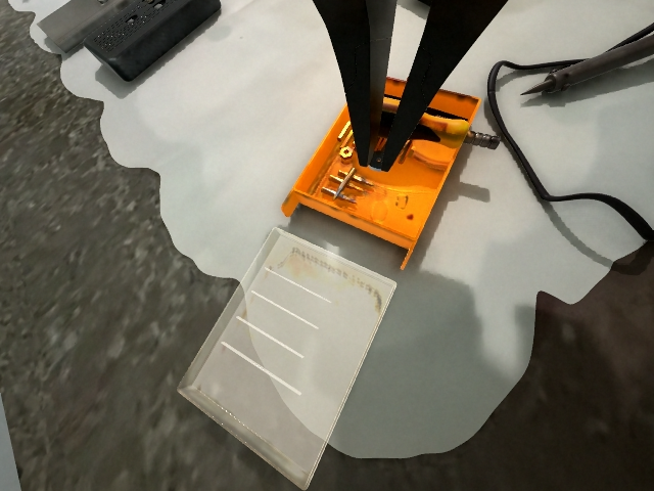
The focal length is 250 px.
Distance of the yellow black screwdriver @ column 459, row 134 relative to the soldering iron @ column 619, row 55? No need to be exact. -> 13 centimetres.
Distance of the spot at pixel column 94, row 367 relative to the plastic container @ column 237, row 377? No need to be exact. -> 10 centimetres.
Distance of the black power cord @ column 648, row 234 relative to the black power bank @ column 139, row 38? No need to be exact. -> 42 centimetres.
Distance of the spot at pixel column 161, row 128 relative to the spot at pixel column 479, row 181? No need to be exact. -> 27 centimetres.
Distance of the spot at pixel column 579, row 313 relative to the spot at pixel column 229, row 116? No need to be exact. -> 29 centimetres.
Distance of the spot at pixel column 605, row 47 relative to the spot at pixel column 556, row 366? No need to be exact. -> 24 centimetres.
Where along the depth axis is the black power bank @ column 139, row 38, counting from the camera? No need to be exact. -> 24 centimetres.
